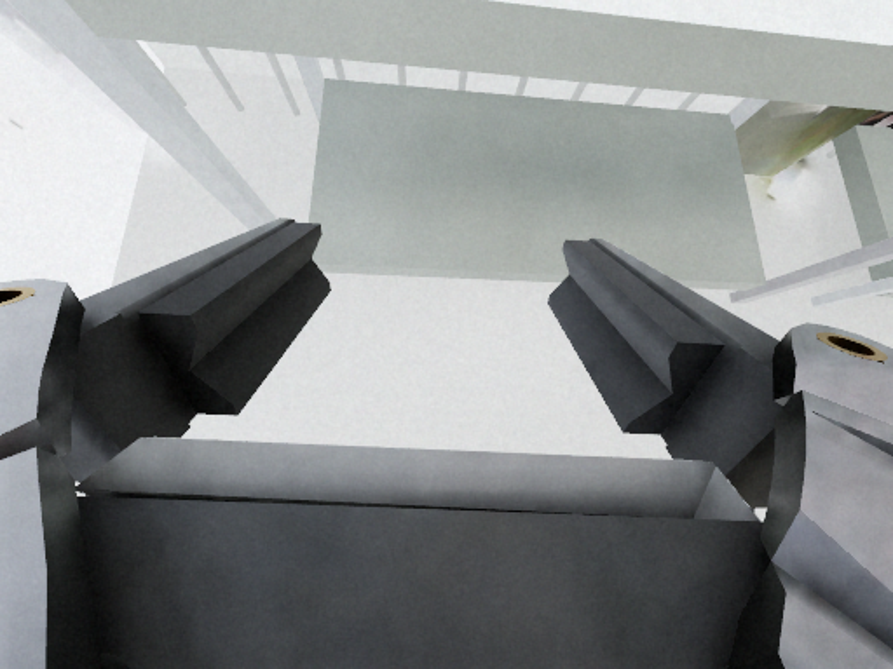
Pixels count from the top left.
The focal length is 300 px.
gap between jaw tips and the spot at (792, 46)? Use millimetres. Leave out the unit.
370
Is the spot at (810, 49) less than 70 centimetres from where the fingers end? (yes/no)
yes
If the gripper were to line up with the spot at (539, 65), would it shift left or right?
right
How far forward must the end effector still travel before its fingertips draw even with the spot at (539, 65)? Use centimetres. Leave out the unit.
24
